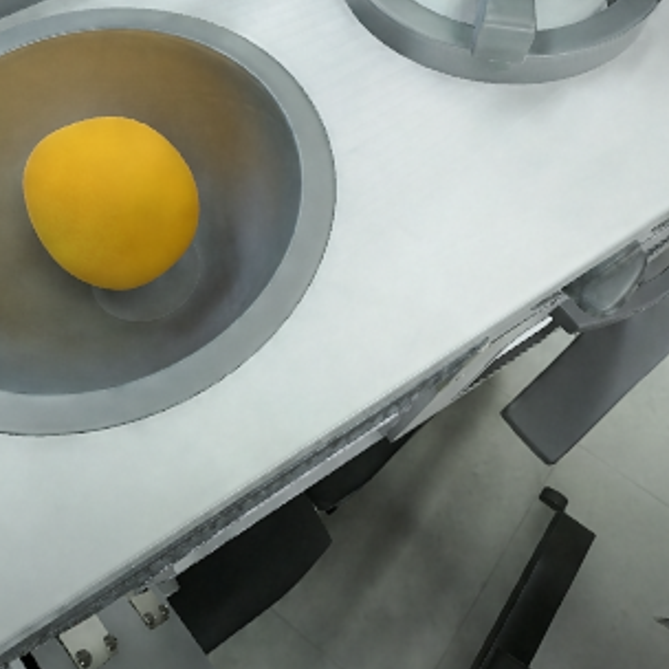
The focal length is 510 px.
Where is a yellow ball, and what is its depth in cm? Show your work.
Position in the image: (100, 207)
Opposite edges: (44, 245), (180, 154)
Apparent size = sqrt((180 - 44)**2 + (245 - 154)**2) = 164 px
Actual size ~ 6.1 cm
Distance from the camera = focal length * actual size / apparent size = 510 * 6.1 / 164 = 19.0 cm
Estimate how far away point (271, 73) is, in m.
0.186
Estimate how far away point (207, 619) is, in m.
0.507
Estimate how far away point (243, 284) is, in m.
0.209
